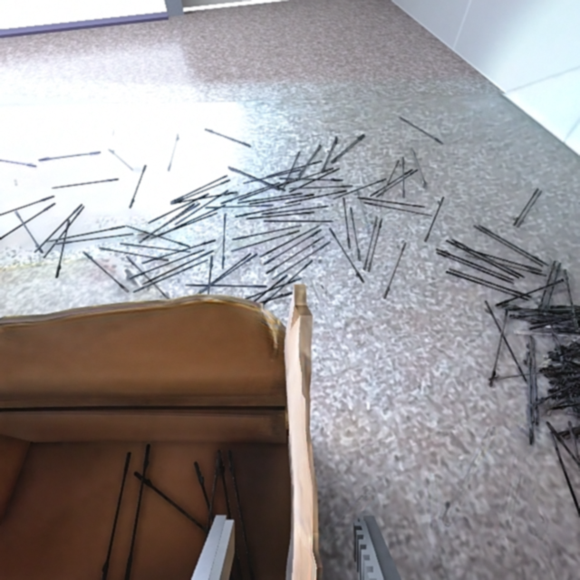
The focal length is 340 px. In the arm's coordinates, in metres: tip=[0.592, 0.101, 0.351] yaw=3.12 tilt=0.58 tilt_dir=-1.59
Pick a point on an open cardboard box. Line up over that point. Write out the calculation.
Open cardboard box: at (66, 477)
Where the gripper would land: (291, 517)
Offset right in the picture ≈ -0.239 m
Offset up in the picture ≈ 0.036 m
Picture right, in the arm's axes = (cos(yaw), sin(yaw)) = (cos(3.12), sin(3.12)) = (-1.000, 0.022)
Picture up, in the arm's axes = (-sin(yaw), cos(yaw)) = (-0.022, -1.000)
Move = offset right × picture right + offset up × picture up = -0.239 × (-1.000, 0.022) + 0.036 × (-0.022, -1.000) = (0.238, -0.041) m
Goal = tip + move = (0.592, 0.101) + (0.238, -0.041) = (0.830, 0.060) m
Length of the move = √(0.238² + (-0.041)²) = 0.242 m
Lined up before moving (within 0.02 m)? 0.242 ≥ 0.02, so no
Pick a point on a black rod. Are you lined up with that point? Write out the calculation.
Black rod: at (104, 574)
Where the gripper would land: (291, 517)
Offset right in the picture ≈ -0.173 m
Offset up in the picture ≈ -0.044 m
Picture right, in the arm's axes = (cos(yaw), sin(yaw)) = (cos(3.12), sin(3.12)) = (-1.000, 0.022)
Picture up, in the arm's axes = (-sin(yaw), cos(yaw)) = (-0.022, -1.000)
Move = offset right × picture right + offset up × picture up = -0.173 × (-1.000, 0.022) + (-0.044) × (-0.022, -1.000) = (0.174, 0.040) m
Goal = tip + move = (0.592, 0.101) + (0.174, 0.040) = (0.766, 0.141) m
Length of the move = √(0.174² + 0.040²) = 0.179 m
Lined up (within 0.02 m)? 0.179 ≥ 0.02, so no
